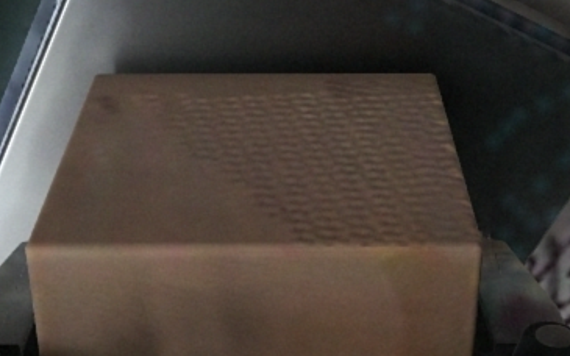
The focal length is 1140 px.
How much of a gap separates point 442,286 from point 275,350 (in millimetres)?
24

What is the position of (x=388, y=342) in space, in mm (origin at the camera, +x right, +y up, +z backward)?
(14, -22, -154)

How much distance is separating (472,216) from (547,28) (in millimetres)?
63

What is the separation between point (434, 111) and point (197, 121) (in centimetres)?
3.8

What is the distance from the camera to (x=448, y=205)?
157mm

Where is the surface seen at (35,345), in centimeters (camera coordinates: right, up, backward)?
(-3.5, -2.4, -16.2)

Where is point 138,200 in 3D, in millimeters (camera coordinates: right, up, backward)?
(-20, -3, -159)

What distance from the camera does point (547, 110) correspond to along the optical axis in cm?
20.8

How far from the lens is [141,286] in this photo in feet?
0.494

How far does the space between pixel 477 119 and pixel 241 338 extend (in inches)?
2.97

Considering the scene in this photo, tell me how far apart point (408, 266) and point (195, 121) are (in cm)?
4.9

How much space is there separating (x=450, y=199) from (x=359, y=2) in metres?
0.053

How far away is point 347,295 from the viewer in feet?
0.495

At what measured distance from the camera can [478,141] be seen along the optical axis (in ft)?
0.692

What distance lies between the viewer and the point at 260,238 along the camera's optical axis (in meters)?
0.149

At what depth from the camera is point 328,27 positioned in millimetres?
201

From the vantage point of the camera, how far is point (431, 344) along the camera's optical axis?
15.4cm

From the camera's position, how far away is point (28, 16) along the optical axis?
0.206 metres
